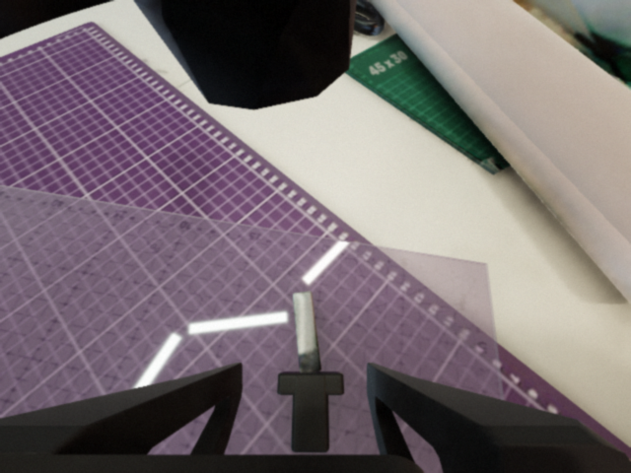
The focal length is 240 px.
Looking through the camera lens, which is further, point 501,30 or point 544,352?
point 501,30

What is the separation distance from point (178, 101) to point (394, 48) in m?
0.22

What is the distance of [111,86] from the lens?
0.765 feet

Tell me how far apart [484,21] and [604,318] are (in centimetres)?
23.4

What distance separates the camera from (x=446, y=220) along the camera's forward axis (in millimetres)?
173

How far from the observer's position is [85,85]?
0.23 meters

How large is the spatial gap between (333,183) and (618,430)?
206mm

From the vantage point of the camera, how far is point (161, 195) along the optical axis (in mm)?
179

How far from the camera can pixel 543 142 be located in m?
0.15

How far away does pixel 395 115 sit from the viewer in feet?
0.72

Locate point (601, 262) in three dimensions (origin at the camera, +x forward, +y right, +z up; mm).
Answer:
(138, 163, -15)

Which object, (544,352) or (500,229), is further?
(500,229)

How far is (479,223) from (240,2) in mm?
199

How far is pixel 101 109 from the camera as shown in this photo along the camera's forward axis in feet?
0.72

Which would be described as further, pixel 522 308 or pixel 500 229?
pixel 500 229

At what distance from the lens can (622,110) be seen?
0.15m

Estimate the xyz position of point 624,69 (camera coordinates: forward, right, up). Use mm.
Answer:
(225, 286, 155)

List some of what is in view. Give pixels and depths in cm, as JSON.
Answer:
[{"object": "purple gridded cutting mat", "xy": [74, 109], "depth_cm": 21.9}]
